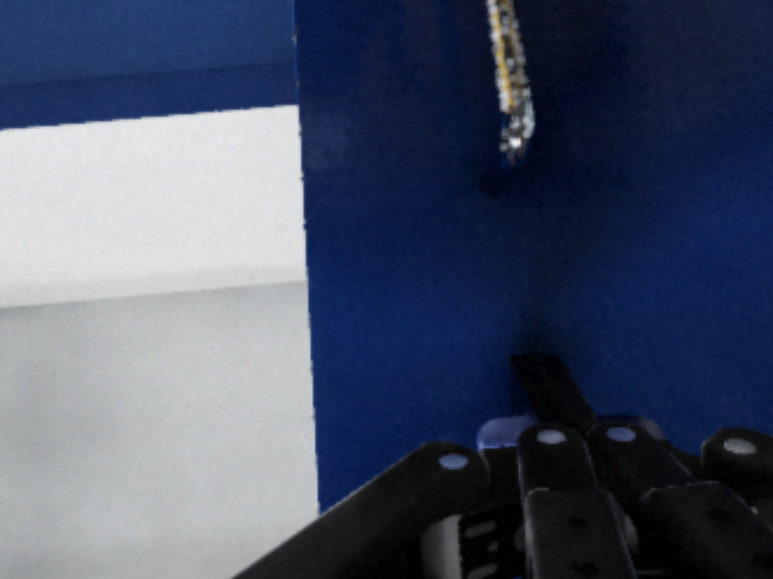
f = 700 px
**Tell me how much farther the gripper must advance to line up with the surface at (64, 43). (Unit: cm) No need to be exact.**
16 cm

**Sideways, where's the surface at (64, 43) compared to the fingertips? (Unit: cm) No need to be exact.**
left: 18 cm

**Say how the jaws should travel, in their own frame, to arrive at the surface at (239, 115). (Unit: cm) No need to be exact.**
left: 10 cm / up: 6 cm / forward: 14 cm

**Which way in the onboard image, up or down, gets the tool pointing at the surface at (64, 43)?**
up

